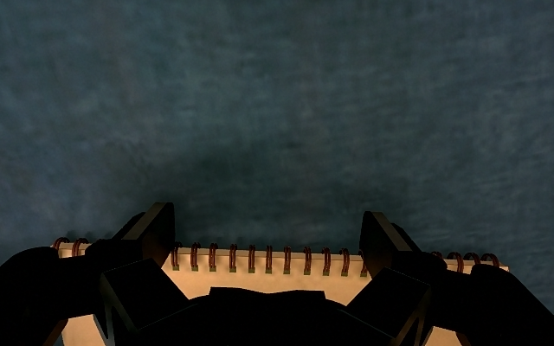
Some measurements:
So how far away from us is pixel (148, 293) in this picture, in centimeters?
Roughly 7.4 centimeters.
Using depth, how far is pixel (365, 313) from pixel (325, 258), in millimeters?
It's about 72 millimeters.
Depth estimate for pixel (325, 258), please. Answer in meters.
0.144 meters.
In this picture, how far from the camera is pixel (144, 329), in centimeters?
About 6.1 centimeters.
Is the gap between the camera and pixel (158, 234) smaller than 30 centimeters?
yes
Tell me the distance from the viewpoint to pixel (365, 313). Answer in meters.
Somewhere near 0.072 meters.
